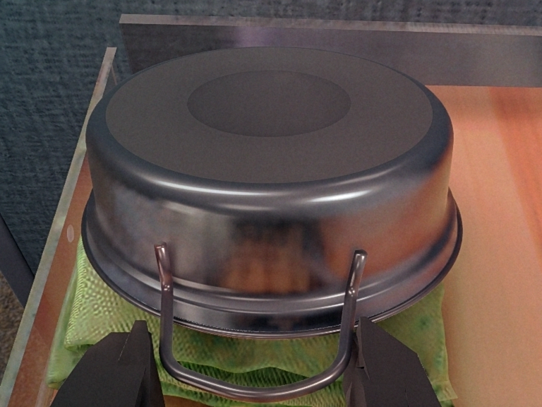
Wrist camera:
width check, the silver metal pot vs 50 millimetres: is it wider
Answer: yes
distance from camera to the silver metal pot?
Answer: 108 millimetres
